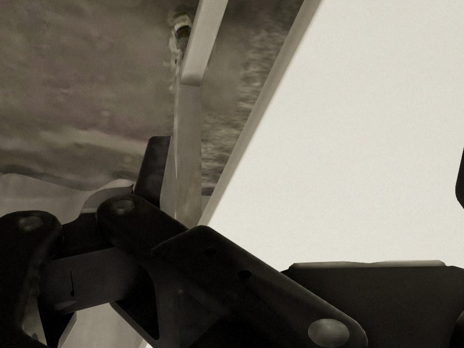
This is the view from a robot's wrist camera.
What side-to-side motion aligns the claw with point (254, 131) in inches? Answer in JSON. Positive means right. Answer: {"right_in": -0.4}
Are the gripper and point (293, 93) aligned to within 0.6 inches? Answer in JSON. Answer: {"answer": false}
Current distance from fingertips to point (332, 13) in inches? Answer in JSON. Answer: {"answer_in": 4.9}
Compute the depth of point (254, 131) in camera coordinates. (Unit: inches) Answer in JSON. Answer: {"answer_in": 14.2}
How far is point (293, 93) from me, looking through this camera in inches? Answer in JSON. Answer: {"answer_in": 12.9}
